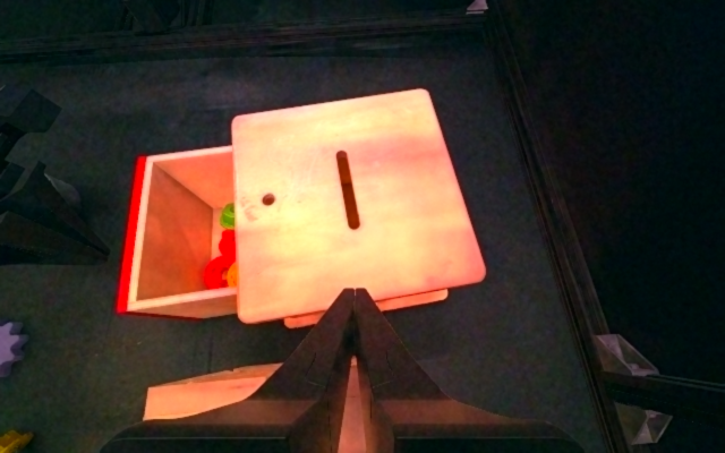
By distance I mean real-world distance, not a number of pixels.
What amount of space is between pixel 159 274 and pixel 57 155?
0.868 ft

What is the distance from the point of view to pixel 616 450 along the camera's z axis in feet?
0.77

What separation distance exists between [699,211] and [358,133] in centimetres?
22.0

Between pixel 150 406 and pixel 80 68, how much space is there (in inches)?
18.11

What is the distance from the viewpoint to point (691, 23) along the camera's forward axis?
178 mm

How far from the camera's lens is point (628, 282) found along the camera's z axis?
233 mm

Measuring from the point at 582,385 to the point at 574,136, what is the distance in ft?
0.73

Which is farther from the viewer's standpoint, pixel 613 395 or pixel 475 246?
pixel 613 395

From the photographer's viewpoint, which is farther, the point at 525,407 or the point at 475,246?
the point at 525,407

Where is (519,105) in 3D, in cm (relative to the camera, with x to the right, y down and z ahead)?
(17.7, -13.6, 33.1)

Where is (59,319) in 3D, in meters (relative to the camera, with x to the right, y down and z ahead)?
(-0.283, 0.087, 0.275)

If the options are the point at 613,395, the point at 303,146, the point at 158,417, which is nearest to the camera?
the point at 158,417

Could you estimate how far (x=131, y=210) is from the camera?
8.18 inches

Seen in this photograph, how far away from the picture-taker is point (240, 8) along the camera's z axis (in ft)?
1.37

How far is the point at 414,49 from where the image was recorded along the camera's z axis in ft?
1.27

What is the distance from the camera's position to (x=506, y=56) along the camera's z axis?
363 millimetres

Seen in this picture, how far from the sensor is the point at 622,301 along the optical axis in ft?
0.79
